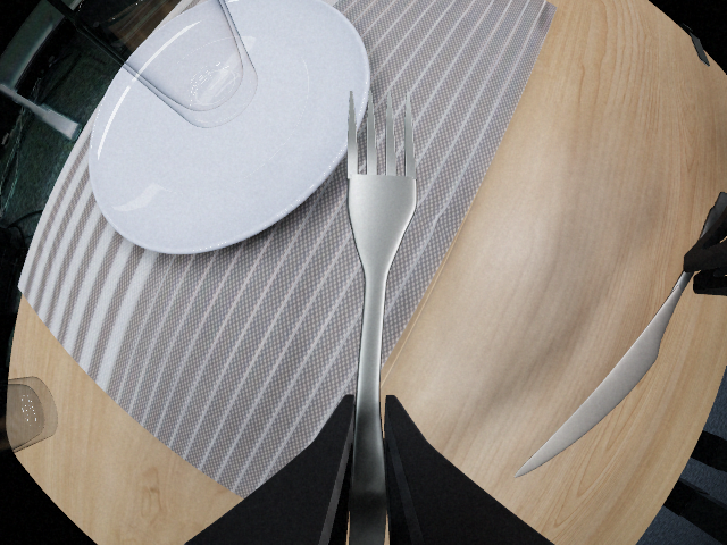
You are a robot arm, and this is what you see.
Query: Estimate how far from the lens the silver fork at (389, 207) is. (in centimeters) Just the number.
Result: 10.9
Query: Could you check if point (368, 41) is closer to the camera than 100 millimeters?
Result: No
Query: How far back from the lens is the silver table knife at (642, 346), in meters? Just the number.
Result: 0.123
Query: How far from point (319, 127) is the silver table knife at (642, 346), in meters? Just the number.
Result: 0.209
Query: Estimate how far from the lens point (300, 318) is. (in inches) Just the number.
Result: 7.0
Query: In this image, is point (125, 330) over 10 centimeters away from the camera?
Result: Yes
